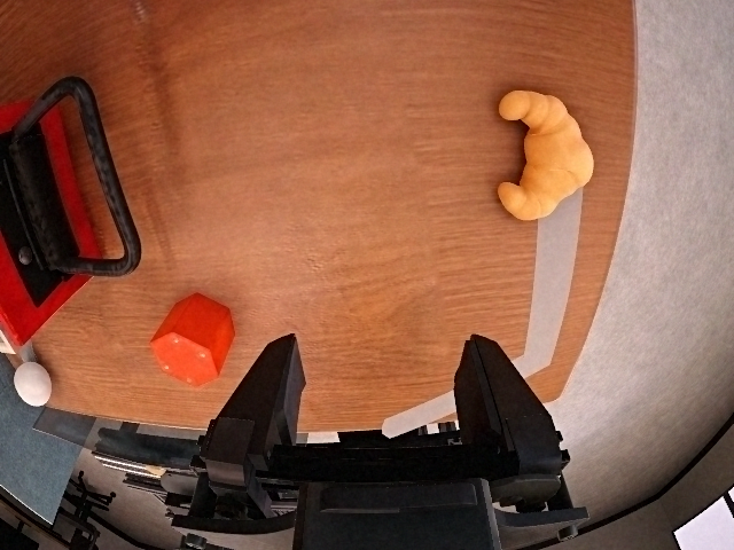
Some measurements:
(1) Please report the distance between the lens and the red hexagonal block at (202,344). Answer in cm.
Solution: 16.3
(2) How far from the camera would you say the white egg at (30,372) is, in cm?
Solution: 20.2
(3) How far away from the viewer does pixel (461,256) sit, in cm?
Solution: 18.3
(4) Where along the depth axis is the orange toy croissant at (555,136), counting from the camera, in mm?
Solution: 134
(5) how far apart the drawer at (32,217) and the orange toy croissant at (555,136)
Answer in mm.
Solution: 257
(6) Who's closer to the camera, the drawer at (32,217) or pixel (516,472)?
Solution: pixel (516,472)
